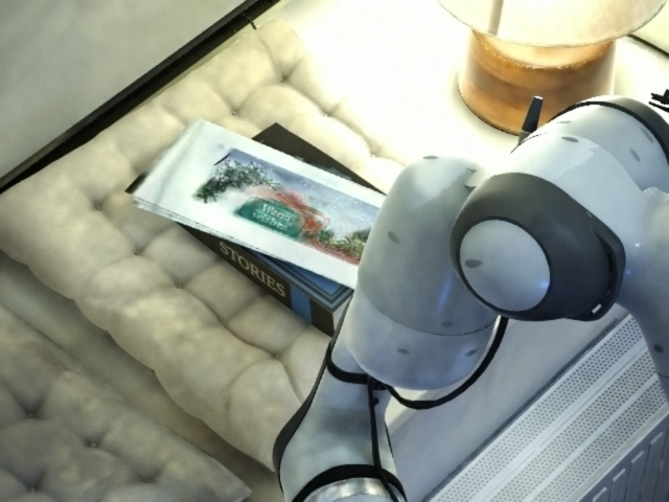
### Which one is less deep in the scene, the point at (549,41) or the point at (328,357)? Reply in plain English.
Comparing the point at (549,41) and the point at (328,357), the smaller distance from the camera belongs to the point at (328,357).

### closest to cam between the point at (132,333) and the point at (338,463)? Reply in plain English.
Of the point at (132,333) and the point at (338,463), the shallower in depth is the point at (338,463).

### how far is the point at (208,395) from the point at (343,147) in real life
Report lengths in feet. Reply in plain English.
The vector from the point at (343,147) to the point at (208,395) has a length of 1.1 feet.

